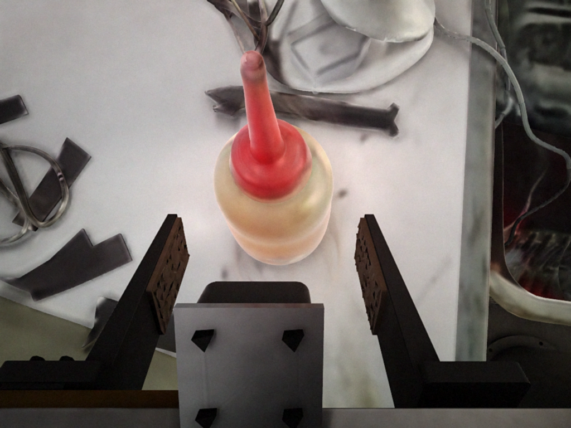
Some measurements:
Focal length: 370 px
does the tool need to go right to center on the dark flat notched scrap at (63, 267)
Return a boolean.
false
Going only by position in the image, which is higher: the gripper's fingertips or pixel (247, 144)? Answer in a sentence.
Pixel (247, 144) is higher in the image.
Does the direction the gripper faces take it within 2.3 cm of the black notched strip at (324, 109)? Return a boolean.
false
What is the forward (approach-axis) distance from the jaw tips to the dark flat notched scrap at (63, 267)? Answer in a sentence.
Counting only the direction the gripper points, the dark flat notched scrap at (63, 267) is ahead of the jaw tips by 4.8 cm.
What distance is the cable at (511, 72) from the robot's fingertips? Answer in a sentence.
Right now, the cable at (511, 72) is 24.5 cm from the gripper tips.
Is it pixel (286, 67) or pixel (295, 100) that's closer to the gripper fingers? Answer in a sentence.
Checking pixel (286, 67) against pixel (295, 100), the one nearer my gripper is pixel (295, 100).
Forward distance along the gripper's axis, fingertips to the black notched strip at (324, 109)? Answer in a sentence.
The forward distance from the fingertips along the approach axis to the black notched strip at (324, 109) is 13.3 cm.
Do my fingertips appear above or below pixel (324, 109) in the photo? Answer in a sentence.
In the photo, the fingertips are below pixel (324, 109).
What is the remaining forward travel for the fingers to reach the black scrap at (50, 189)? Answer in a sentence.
In the gripper's forward direction, the gap from the tips to the black scrap at (50, 189) measures 9.0 cm.
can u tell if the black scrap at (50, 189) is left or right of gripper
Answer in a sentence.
To reach the black scrap at (50, 189), the hand has to go left.
